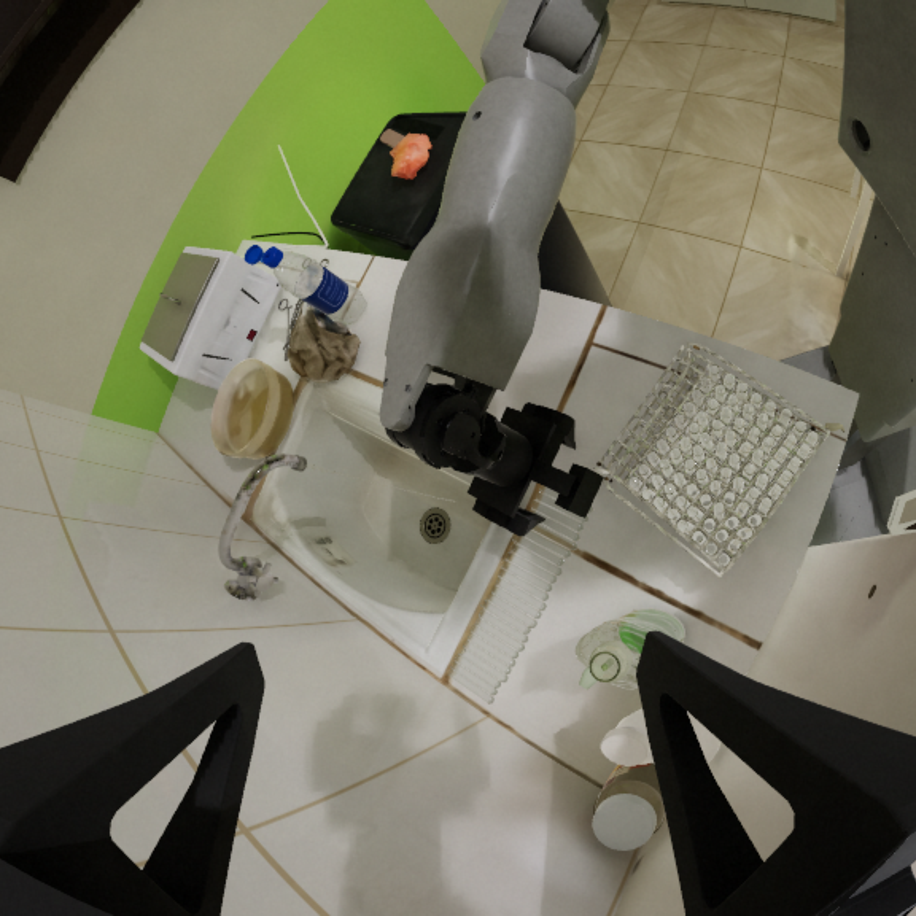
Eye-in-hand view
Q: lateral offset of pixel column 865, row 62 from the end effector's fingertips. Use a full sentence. The lateral offset of pixel column 865, row 62 from the gripper fingertips is 26.1 centimeters right.
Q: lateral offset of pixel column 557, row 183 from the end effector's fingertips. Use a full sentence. The lateral offset of pixel column 557, row 183 from the gripper fingertips is 9.0 centimeters right.
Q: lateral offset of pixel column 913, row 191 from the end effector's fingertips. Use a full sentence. The lateral offset of pixel column 913, row 191 from the gripper fingertips is 29.9 centimeters right.
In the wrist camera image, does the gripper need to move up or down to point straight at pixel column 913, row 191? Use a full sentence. Per the wrist feed, pointing the jaws at pixel column 913, row 191 needs a move up.
